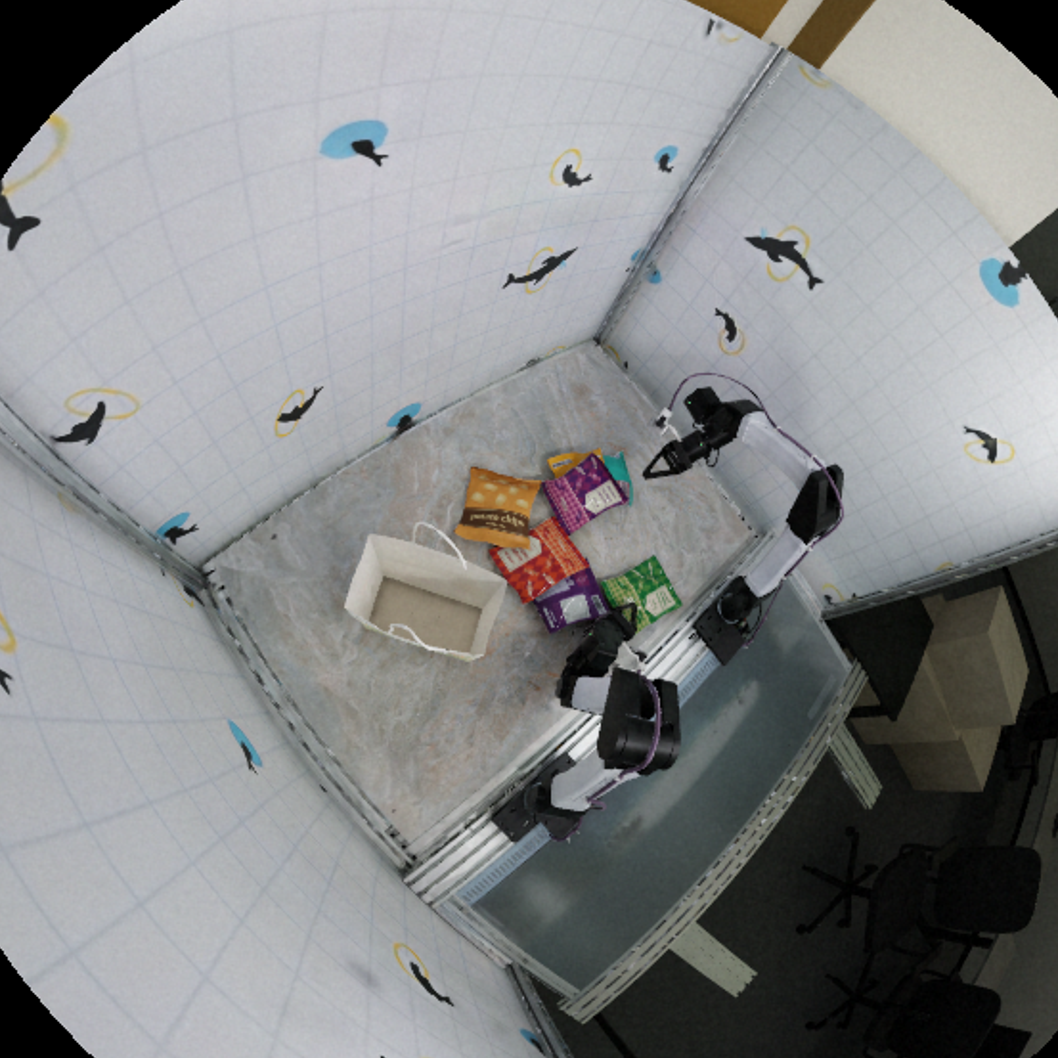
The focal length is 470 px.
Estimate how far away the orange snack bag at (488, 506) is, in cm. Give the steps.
Real size ≈ 13.9 cm
Edges: (465, 501), (529, 515)
Size in the image = sqrt((529 - 465)^2 + (515 - 501)^2) = 66 px
Depth = focal length * real size / size in the image = 470 * 13.9 / 66 = 99.0 cm
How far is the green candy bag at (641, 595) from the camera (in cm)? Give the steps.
Real size ≈ 12.6 cm
Edges: (627, 570), (656, 620)
Size in the image = sqrt((656 - 627)^2 + (620 - 570)^2) = 58 px
Depth = focal length * real size / size in the image = 470 * 12.6 / 58 = 102.1 cm
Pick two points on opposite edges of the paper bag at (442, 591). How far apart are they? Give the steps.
Real size ≈ 22.0 cm
Edges: (359, 563), (499, 611)
Size in the image = sqrt((499 - 359)^2 + (611 - 563)^2) = 148 px
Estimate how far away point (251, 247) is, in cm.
35.3
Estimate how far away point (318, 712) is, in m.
0.76
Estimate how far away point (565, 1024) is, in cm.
127.3
